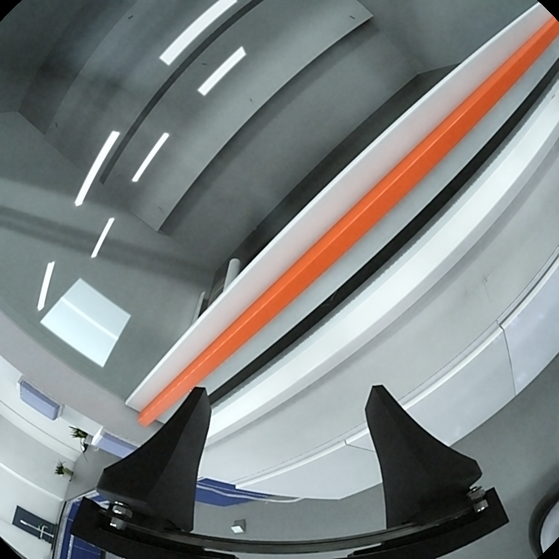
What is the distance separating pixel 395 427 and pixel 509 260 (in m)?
0.353

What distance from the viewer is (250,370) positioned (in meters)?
0.422

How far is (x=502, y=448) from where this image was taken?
1.707 ft

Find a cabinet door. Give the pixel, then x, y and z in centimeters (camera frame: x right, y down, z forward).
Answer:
(485, 378), at (43.7, 21.0, 40.9)

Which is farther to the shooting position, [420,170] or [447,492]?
[420,170]

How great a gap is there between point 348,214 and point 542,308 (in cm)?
47.4

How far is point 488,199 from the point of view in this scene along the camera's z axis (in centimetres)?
23.4

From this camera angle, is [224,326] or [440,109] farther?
[224,326]

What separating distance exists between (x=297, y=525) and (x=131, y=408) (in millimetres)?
1083

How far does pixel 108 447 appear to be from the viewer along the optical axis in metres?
0.389

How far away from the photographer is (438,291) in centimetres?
28.8

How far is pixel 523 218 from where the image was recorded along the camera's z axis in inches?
9.71

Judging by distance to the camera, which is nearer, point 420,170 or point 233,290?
point 420,170

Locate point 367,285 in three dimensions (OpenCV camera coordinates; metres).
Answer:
(0.110, 0.008, 0.318)

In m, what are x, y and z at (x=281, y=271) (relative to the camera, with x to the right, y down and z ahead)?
(0.003, -0.009, 0.301)

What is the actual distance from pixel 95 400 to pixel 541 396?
50.10 inches

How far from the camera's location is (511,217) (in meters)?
0.245

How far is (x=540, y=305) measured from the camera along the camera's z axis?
12.86 inches
